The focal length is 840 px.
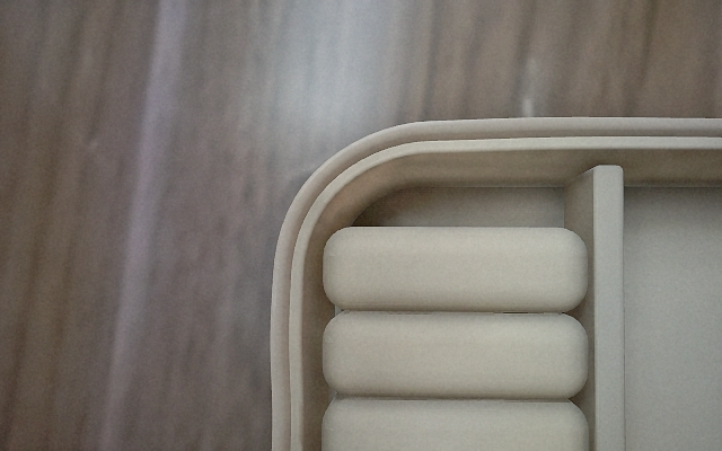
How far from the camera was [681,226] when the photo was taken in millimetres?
130

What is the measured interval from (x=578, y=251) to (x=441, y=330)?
0.068 ft

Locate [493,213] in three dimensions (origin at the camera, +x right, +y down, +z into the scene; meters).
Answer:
(0.021, -0.002, 0.132)

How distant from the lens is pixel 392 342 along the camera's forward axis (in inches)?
4.36

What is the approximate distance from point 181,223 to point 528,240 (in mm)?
59

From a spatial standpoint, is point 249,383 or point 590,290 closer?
point 590,290

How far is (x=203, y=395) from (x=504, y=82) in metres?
0.071

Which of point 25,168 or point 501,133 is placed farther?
point 25,168

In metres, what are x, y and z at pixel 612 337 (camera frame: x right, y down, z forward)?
(0.032, 0.014, 0.108)

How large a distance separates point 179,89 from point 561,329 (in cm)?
7.3

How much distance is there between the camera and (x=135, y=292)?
0.138 meters

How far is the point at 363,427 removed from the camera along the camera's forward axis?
11.1cm

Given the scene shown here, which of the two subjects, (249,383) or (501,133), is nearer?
(501,133)

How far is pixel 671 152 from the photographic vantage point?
11.0cm

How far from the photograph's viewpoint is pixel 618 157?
11.4 cm

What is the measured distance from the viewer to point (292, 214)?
10.9cm

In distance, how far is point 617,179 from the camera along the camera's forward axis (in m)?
0.109

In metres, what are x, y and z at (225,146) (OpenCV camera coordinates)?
(-0.022, -0.013, 0.139)

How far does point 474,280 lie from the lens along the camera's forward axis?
0.111m

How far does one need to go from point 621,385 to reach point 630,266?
0.028 m
